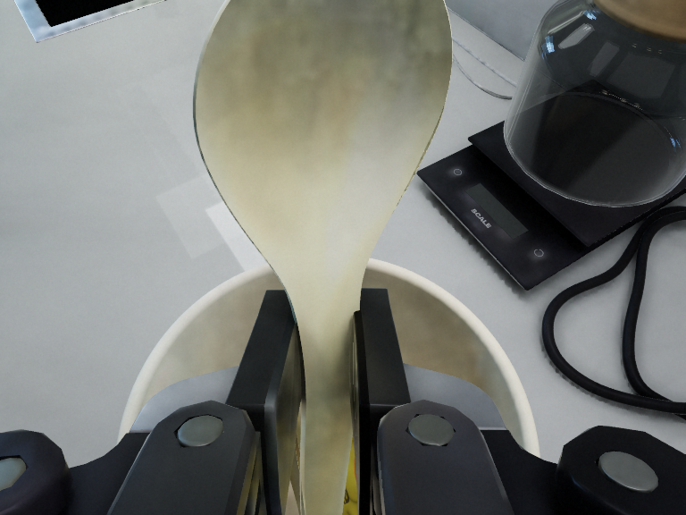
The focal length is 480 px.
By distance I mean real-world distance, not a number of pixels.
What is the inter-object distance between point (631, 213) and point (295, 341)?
0.315 m

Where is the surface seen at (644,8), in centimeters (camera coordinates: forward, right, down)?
(23.8, 15.0, -12.3)

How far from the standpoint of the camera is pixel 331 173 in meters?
0.076

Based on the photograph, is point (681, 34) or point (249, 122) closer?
point (249, 122)

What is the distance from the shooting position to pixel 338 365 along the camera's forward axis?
0.089 m

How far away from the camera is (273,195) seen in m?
0.073

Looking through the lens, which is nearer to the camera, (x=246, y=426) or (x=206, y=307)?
(x=246, y=426)

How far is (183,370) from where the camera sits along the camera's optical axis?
121mm

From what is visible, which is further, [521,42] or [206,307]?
[521,42]

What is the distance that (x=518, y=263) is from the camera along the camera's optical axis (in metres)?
0.315

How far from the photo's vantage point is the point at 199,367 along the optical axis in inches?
5.01

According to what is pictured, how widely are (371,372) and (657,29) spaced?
0.867ft

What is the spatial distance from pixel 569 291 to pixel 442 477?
29.4 cm

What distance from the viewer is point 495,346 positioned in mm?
111

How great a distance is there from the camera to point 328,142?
0.242 feet

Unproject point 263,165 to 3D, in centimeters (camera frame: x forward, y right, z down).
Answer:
(7.1, -1.2, -1.3)
